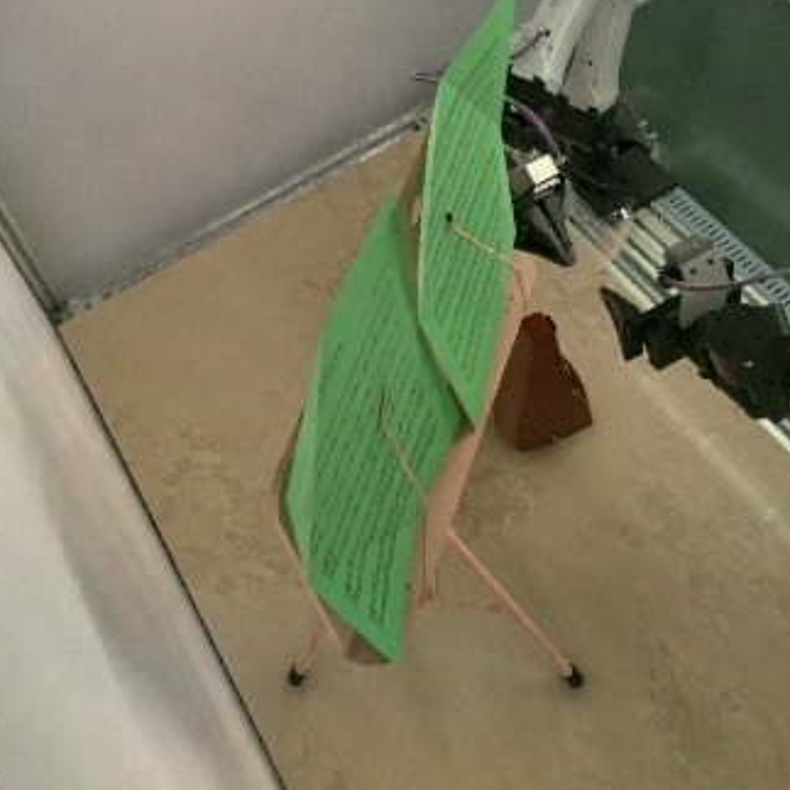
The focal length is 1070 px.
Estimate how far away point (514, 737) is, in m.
1.136
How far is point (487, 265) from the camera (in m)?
0.887
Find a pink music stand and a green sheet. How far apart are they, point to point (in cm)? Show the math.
Pink music stand: at (514, 309), depth: about 93.4 cm
Green sheet: at (463, 324), depth: about 84.7 cm
Difference across the image: about 6.1 cm
Depth difference = 93.4 - 84.7 = 8.7 cm
Distance = sqrt(difference across the image^2 + depth difference^2) = sqrt(6.1^2 + 8.7^2) = 10.6 cm
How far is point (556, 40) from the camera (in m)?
1.241
